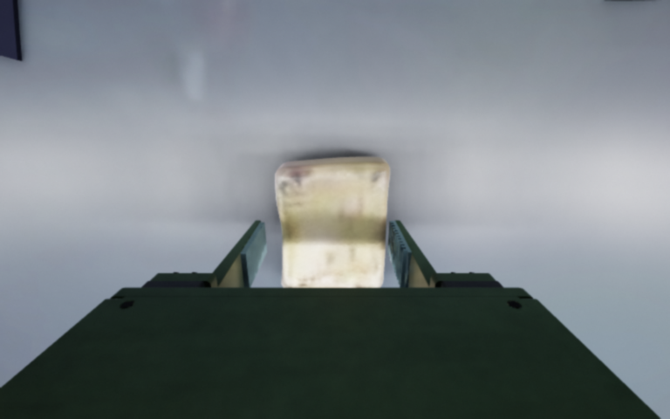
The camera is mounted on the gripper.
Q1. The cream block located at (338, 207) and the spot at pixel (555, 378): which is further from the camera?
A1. The cream block located at (338, 207) sits farther back.

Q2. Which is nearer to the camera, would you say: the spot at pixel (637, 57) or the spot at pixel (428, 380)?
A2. The spot at pixel (428, 380).

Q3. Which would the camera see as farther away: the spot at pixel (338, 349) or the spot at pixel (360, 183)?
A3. The spot at pixel (360, 183) sits farther back.

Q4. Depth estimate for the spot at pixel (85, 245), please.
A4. The spot at pixel (85, 245) sits about 236 mm away.

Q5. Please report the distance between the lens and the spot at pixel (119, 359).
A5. I'd say 81 mm.

